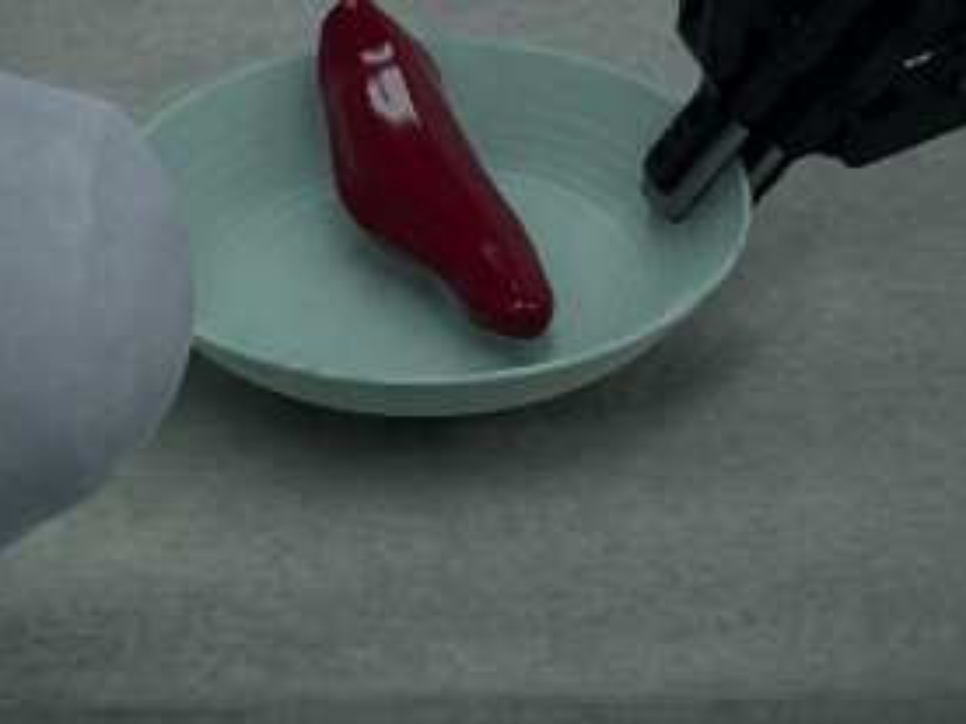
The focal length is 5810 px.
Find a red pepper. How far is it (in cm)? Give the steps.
Position in the image: (400, 180)
Endpoints: (350, 217), (475, 150)
Size in pixels = √((475 - 350)² + (217 - 150)²) = 142 px
Real size ≈ 4.3 cm
Depth = focal length × real size / size in pixels = 5810 × 4.3 / 142 = 175.9 cm
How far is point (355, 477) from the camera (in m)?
1.701
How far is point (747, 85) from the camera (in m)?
1.727
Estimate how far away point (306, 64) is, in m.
1.801
